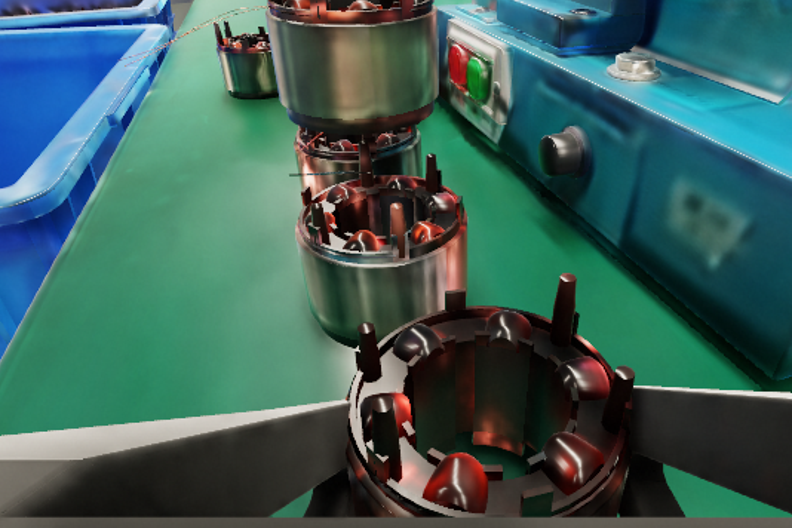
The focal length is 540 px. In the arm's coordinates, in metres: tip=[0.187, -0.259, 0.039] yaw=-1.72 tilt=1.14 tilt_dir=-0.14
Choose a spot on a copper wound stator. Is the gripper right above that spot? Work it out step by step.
Copper wound stator: at (387, 86)
Where the gripper would land: (482, 498)
Error right in the picture ≈ -0.024 m
Error up in the picture ≈ 0.077 m
Picture right, in the arm's axes = (cos(yaw), sin(yaw)) = (cos(-1.72), sin(-1.72)) = (-0.149, -0.989)
Picture up, in the arm's axes = (-sin(yaw), cos(yaw)) = (0.989, -0.149)
Move = error right · picture right + error up · picture up = -0.024 · (-0.149, -0.989) + 0.077 · (0.989, -0.149) = (0.080, 0.012) m
Target = tip + move = (0.187, -0.259) + (0.080, 0.012) = (0.267, -0.247) m
Distance to move = √(0.080² + 0.012²) = 0.081 m
Lined up (within 0.02 m)? 0.081 ≥ 0.02, so no
